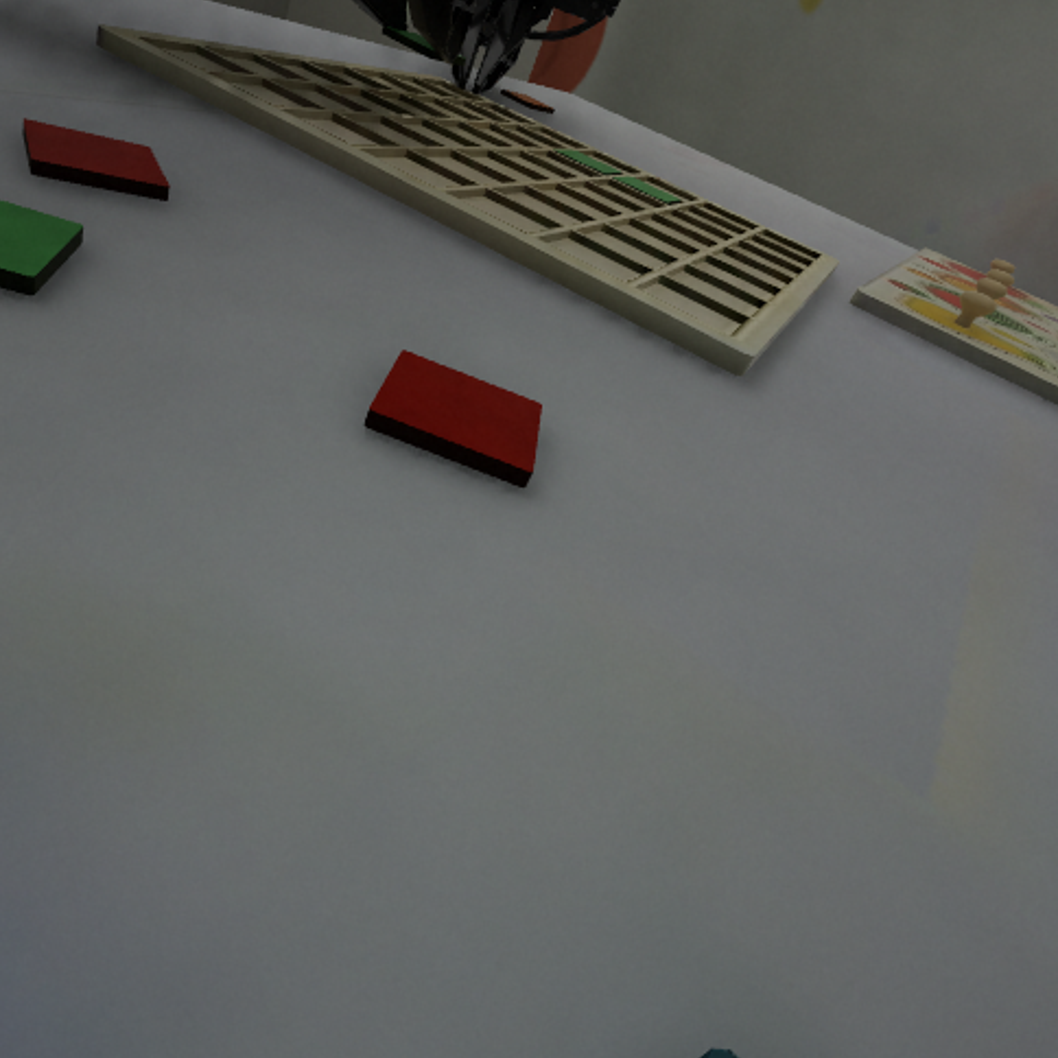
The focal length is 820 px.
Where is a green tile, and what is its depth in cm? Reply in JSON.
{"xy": [1, 254], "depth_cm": 11.5}
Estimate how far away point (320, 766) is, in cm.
6.8
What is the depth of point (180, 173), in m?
0.179
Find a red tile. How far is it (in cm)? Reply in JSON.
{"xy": [462, 425], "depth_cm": 11.9}
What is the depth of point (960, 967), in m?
0.073
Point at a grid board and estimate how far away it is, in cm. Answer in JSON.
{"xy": [497, 158], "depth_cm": 29.3}
